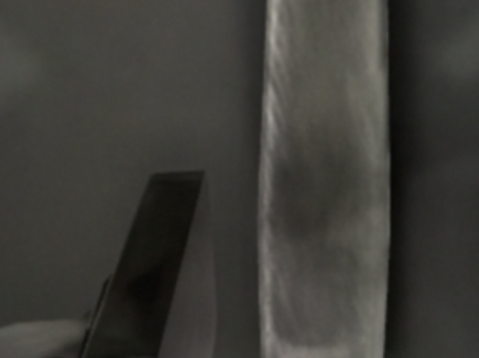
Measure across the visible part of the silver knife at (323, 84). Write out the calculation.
Real size ≈ 1.5 cm
Endpoints: (264, 84), (388, 84)
Size in pixels = 388 - 264 = 124 px
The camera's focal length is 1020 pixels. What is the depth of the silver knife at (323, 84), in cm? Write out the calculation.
Distance from the camera = focal length * real size / size in pixels = 1020 * 1.5 / 124 = 12.3 cm
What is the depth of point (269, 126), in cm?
12.7
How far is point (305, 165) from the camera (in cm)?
13.0
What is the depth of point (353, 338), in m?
0.146
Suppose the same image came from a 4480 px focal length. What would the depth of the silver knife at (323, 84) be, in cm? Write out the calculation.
Distance from the camera = focal length * real size / size in pixels = 4480 * 1.5 / 124 = 54.2 cm
